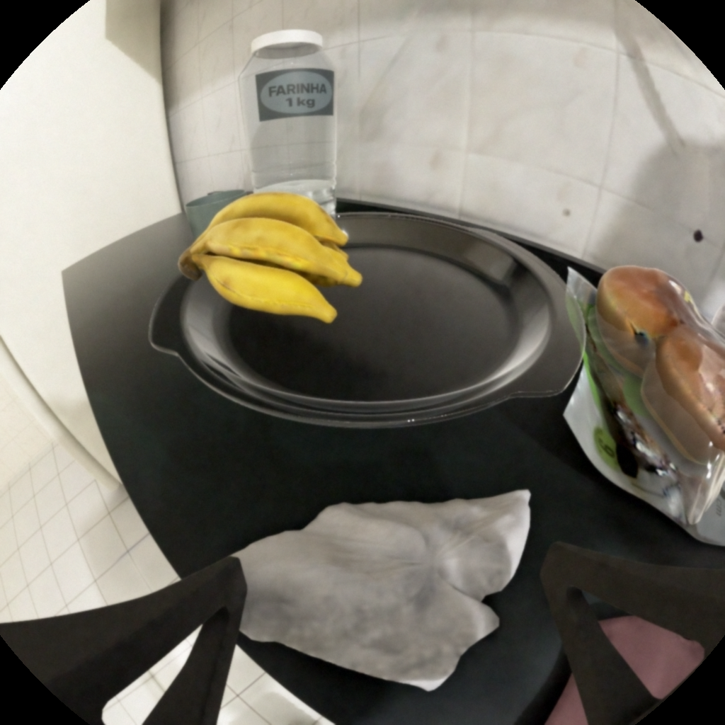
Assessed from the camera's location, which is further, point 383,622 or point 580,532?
point 580,532

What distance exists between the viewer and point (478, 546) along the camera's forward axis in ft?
0.294

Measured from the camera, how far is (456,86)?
24.9cm

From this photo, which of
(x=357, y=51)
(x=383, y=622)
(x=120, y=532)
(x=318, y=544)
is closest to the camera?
(x=383, y=622)

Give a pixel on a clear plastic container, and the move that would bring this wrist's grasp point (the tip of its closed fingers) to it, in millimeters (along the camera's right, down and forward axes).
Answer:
(282, 134), offset (-103, -322, 215)

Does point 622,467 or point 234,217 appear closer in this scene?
point 622,467

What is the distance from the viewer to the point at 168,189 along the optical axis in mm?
656

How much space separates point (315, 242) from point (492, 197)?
24.0cm

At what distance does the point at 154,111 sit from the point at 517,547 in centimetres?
102.2

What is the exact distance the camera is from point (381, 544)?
94 millimetres

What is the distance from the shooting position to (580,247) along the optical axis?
10.85 inches

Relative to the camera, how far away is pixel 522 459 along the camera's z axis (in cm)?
14.5

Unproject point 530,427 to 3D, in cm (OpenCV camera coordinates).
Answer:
(9.7, 3.8, 16.0)

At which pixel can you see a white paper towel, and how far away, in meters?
(415, 585), 0.079 meters

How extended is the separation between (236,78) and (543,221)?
0.622 metres

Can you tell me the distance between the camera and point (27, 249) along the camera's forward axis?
0.397 meters

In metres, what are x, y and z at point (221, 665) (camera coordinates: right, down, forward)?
(-0.034, 0.073, 0.045)

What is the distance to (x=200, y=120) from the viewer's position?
0.536m

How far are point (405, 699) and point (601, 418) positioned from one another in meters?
0.177
